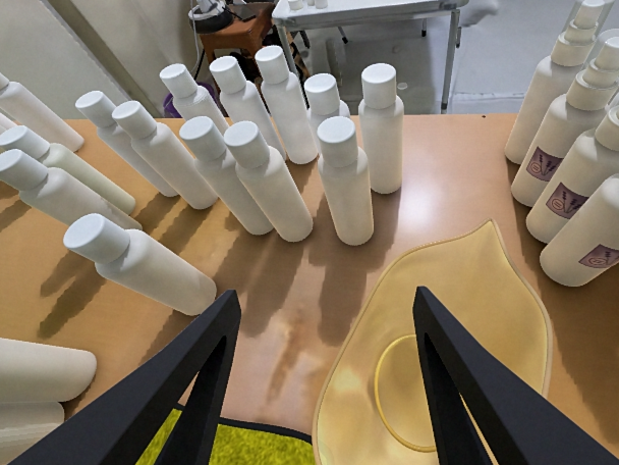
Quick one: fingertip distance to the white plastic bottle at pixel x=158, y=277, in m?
Measured from the fingertips, the white plastic bottle at pixel x=158, y=277 is 0.166 m away.
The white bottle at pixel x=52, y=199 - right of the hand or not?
no
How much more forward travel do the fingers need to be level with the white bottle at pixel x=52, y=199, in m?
Counting only the direction the gripper points, the white bottle at pixel x=52, y=199 is ahead of the jaw tips by 0.141 m.
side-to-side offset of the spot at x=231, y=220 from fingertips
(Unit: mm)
Taken left-right from the claw, the spot at x=231, y=220 is located 115 mm left.
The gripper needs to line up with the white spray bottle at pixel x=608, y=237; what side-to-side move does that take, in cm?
Relative to the jaws, the side-to-side position of the white spray bottle at pixel x=608, y=237 is 16.6 cm right.
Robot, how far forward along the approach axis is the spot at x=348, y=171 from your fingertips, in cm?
The along-axis distance from the fingertips to the spot at x=348, y=171 works out to 11.0 cm.
